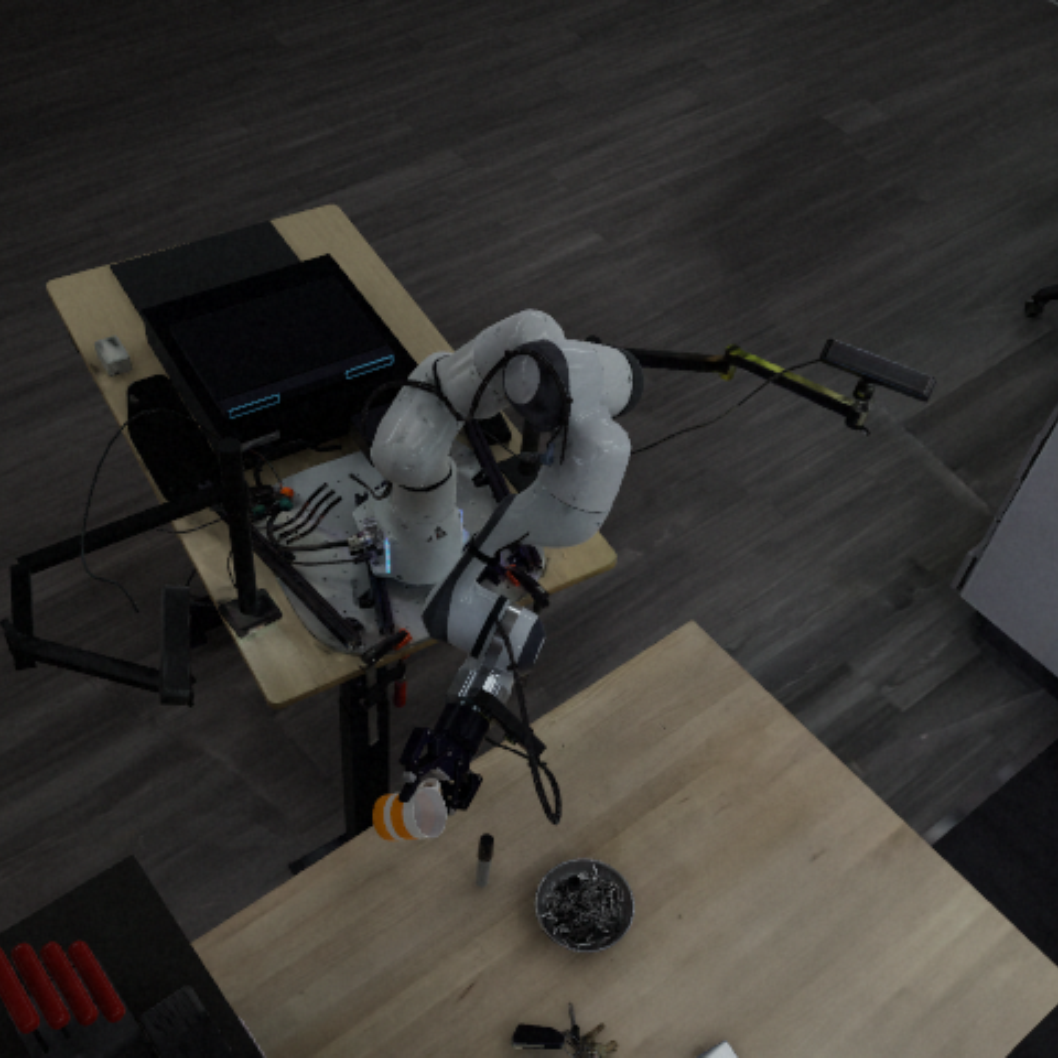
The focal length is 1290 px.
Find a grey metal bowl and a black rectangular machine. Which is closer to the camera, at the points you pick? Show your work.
Grey metal bowl: pixel (574, 865), depth ≈ 191.5 cm
Black rectangular machine: pixel (270, 342), depth ≈ 250.6 cm
Comparison: 191.5 < 250.6
Answer: grey metal bowl
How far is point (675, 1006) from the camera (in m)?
1.819
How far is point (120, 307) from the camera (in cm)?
272.3
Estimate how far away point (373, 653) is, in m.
2.129
